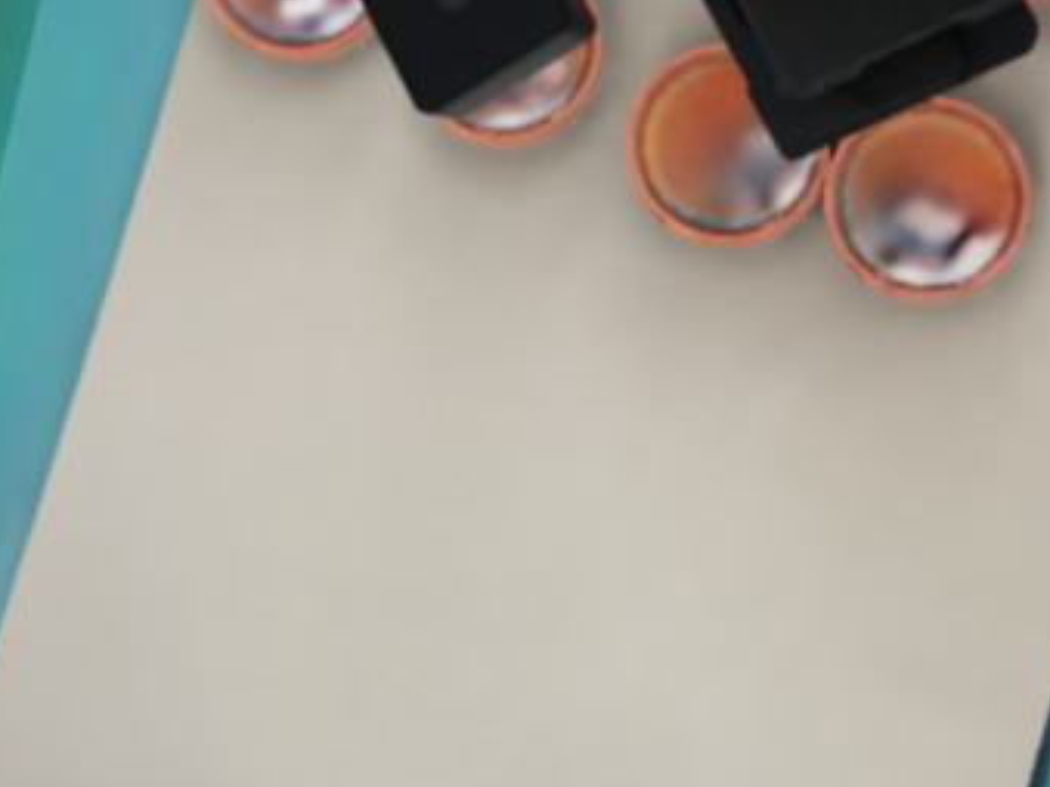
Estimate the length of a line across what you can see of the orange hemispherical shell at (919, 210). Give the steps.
Physical span ≈ 5.6 cm
Opposite edges: (839, 248), (1024, 162)
Apparent span = √((1024 - 839)² + (248 - 162)²) = 204 px
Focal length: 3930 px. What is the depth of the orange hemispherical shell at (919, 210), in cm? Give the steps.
Distance from the camera = focal length · physical span / apparent span = 3930 · 5.6 / 204 = 107.9 cm
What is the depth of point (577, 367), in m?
1.121
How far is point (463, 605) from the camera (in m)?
1.111
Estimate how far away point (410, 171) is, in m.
1.141
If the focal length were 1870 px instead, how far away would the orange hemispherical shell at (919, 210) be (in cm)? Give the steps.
Distance from the camera = focal length · physical span / apparent span = 1870 · 5.6 / 204 = 51.3 cm
